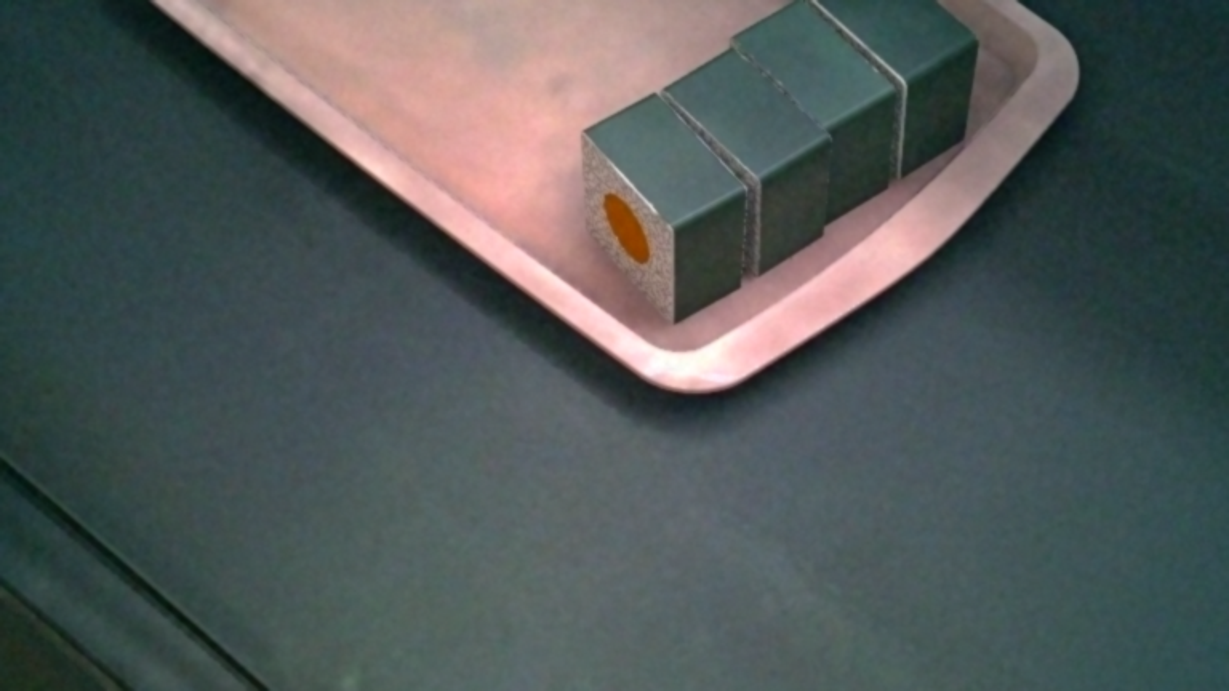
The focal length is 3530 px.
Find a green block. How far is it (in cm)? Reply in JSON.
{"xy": [840, 96], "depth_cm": 83.1}
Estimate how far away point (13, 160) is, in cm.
87.5
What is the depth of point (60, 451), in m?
0.821
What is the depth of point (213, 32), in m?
0.883
